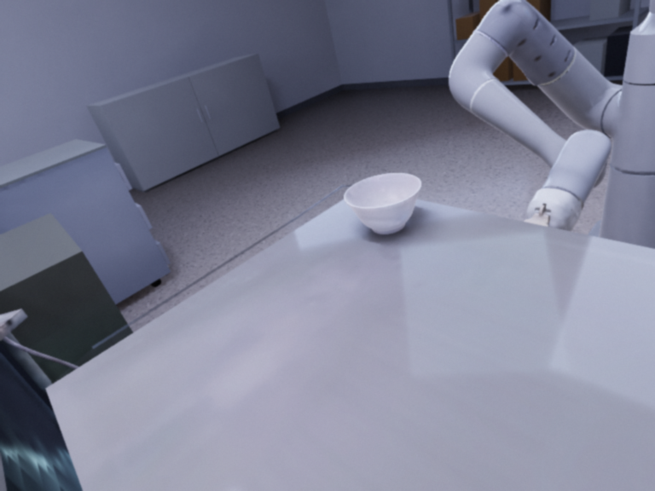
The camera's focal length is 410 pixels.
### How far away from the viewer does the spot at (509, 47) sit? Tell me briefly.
0.957 m.

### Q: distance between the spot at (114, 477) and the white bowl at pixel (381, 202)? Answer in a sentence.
I'd say 0.531 m.

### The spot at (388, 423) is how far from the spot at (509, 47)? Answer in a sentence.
The distance is about 0.921 m.

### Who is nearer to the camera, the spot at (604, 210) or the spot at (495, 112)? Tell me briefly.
The spot at (495, 112), it seems.

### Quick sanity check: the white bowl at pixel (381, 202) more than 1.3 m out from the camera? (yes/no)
no

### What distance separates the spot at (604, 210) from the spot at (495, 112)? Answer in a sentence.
It's about 0.507 m.

